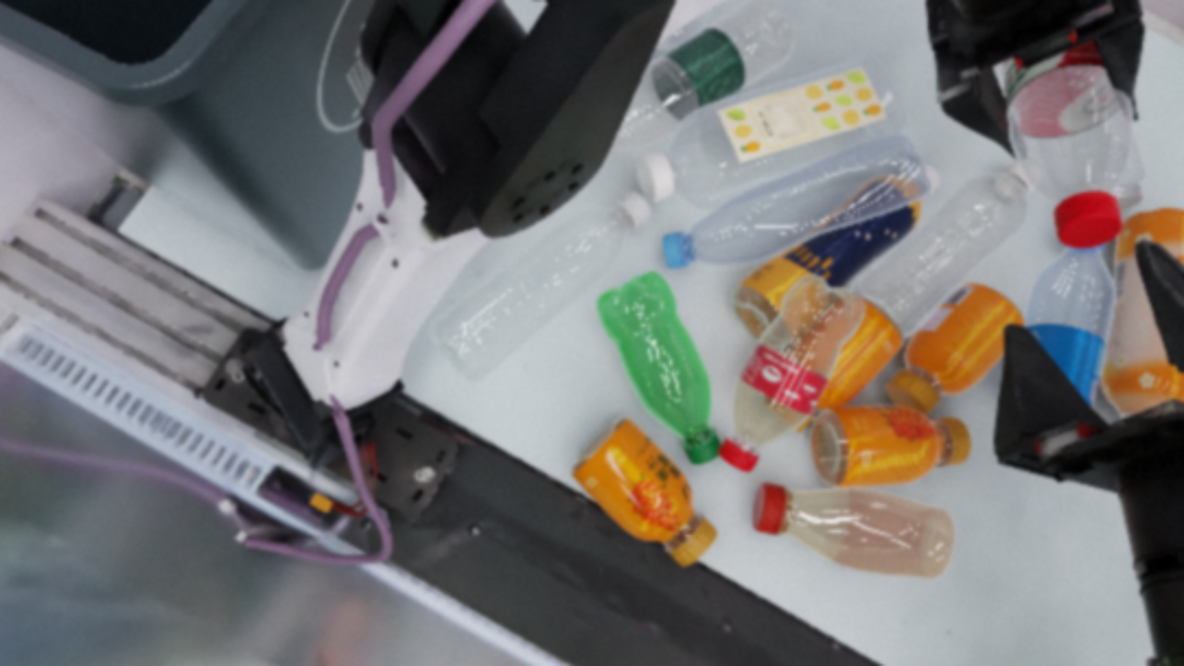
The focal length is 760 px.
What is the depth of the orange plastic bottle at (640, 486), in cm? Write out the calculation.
Physical span ~ 10.7 cm
Edges: (594, 440), (693, 539)
Span in pixels = sqrt((693 - 594)**2 + (539 - 440)**2) = 140 px
Depth = focal length * physical span / span in pixels = 760 * 10.7 / 140 = 58.1 cm
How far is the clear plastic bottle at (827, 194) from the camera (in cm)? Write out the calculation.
Physical span ~ 20.1 cm
Edges: (678, 251), (921, 159)
Span in pixels = sqrt((921 - 678)**2 + (251 - 159)**2) = 260 px
Depth = focal length * physical span / span in pixels = 760 * 20.1 / 260 = 58.8 cm
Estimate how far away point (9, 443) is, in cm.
60.1
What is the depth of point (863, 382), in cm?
61.9
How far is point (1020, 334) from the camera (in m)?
0.47
